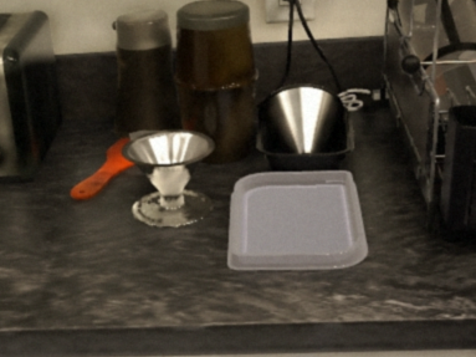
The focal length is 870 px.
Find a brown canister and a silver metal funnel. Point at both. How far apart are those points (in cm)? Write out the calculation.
Brown canister: at (220, 55), depth ≈ 112.3 cm
Silver metal funnel: at (305, 128), depth ≈ 115.3 cm
Difference across the image ≈ 14.8 cm
Depth difference = 115.3 − 112.3 = 3.0 cm
Total distance = √(difference across the image² + depth difference²) = √(14.8² + 3.0²) = 15.1 cm
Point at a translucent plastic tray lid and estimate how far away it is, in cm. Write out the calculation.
Pixel: (267, 231)
Edges: (230, 220), (362, 220)
Size in pixels = 362 − 230 = 132 px
Physical size ≈ 15.1 cm
Distance from the camera = focal length × physical size / size in pixels = 870 × 15.1 / 132 = 99.5 cm
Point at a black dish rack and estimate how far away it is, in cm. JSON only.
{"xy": [425, 138], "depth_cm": 95.5}
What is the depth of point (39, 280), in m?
0.960
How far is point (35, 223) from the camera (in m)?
1.085
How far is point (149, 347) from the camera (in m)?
0.873
